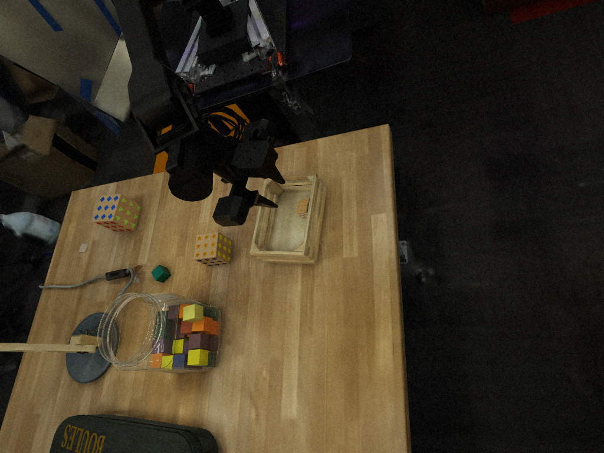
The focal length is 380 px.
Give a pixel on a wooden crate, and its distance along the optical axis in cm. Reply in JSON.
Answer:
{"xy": [298, 233], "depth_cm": 74.0}

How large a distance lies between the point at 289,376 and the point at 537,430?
0.847m

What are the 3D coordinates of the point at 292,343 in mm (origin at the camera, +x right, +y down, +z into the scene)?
(-17, 206, 667)

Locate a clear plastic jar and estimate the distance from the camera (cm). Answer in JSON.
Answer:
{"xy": [190, 331], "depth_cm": 64.5}

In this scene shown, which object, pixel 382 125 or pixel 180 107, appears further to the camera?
pixel 382 125

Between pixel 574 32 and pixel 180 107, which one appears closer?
pixel 180 107

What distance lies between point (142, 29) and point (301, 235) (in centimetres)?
42.0

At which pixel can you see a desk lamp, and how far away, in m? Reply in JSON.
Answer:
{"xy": [81, 371], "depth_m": 0.820}

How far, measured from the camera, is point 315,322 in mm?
664

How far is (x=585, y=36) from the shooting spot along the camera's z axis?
1.412 meters

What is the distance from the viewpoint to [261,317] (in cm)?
70.9

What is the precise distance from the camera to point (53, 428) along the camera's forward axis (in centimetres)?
80.6

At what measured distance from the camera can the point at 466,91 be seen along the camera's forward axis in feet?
5.003

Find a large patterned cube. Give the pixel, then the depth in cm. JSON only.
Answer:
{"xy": [120, 215], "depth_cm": 89.0}

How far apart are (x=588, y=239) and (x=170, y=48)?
1.394m

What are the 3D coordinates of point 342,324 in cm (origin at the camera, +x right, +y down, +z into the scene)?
(7.0, 16.7, 64.4)

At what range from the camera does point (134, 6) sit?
52.0 centimetres

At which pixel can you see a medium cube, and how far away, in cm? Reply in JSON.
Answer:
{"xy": [208, 245], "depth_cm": 75.1}

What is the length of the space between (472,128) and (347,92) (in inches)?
23.46

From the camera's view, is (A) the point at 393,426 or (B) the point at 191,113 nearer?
(B) the point at 191,113

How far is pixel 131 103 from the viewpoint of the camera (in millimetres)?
494

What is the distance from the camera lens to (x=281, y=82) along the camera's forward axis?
2.774ft
